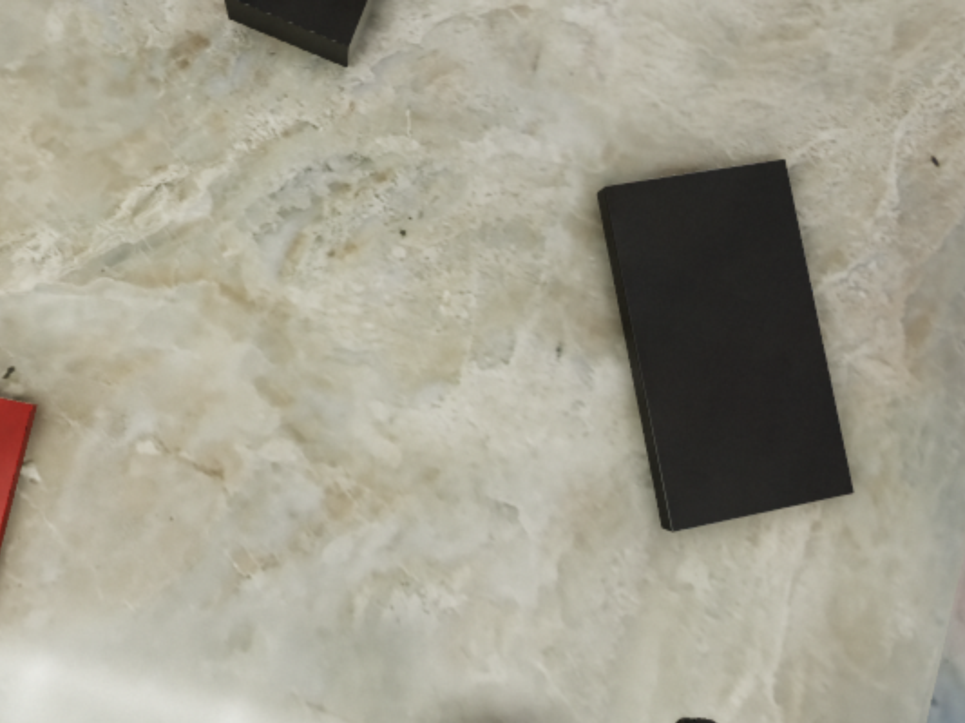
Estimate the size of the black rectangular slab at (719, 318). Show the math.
Real size ≈ 14.0 cm
Edges: (690, 172), (758, 514)
Size in the image = √((758 − 690)² + (514 − 172)²) = 349 px
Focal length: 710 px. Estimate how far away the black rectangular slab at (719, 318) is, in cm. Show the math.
Depth = focal length × real size ÷ size in the image = 710 × 14.0 ÷ 349 = 28.5 cm
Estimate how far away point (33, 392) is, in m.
0.266
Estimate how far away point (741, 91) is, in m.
0.304
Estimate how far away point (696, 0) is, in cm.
30.5
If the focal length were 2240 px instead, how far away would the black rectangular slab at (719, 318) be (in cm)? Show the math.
Depth = focal length × real size ÷ size in the image = 2240 × 14.0 ÷ 349 = 89.9 cm
